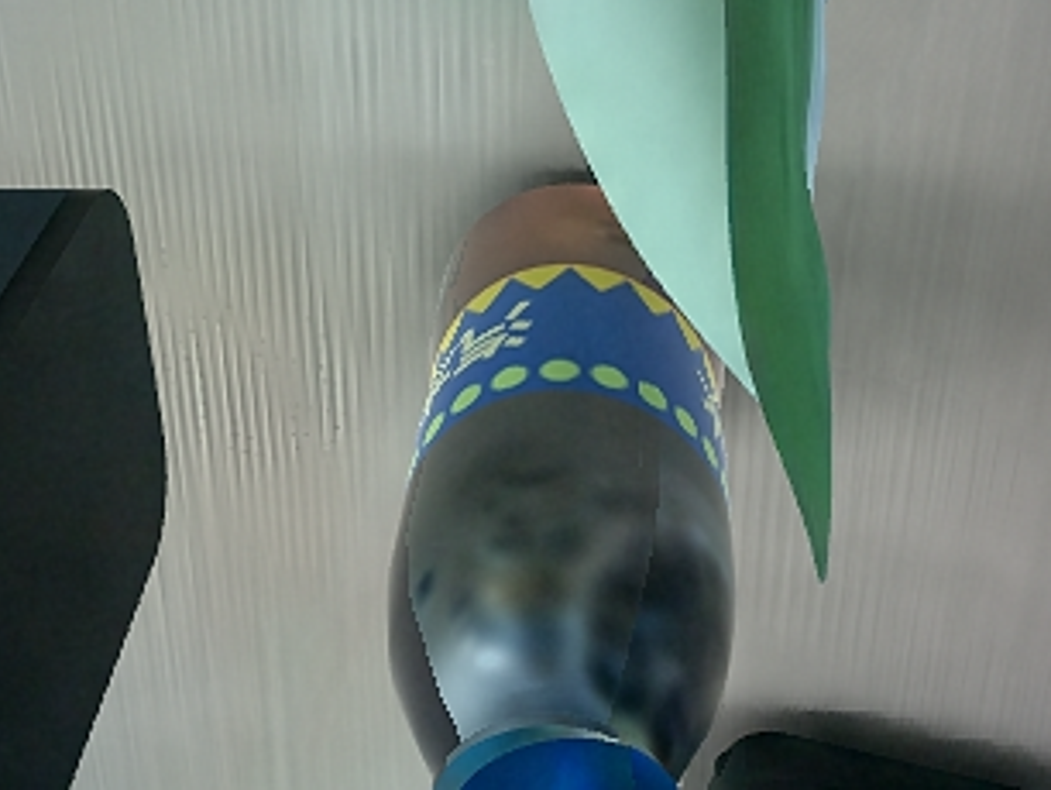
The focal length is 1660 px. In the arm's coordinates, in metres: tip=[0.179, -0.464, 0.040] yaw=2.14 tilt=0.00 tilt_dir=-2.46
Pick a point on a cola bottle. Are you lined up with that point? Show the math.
Cola bottle: at (551, 393)
Spot straight below the gripper: (703, 17)
Gap right in the picture: about -0.015 m
Gap up in the picture: about -0.094 m
Picture right, in the arm's axes = (cos(yaw), sin(yaw)) = (cos(2.14), sin(2.14)) = (-0.539, 0.842)
Picture up, in the arm's axes = (-sin(yaw), cos(yaw)) = (-0.842, -0.539)
Move = gap right * picture right + gap up * picture up = -0.015 * (-0.539, 0.842) + (-0.094) * (-0.842, -0.539) = (0.087, 0.038) m
New position = tip + move = (0.179, -0.464) + (0.087, 0.038) = (0.266, -0.426) m
Length of the move = sqrt(0.087^2 + 0.038^2) = 0.095 m
Lined up (within 0.02 m)? 0.095 >= 0.02, so no
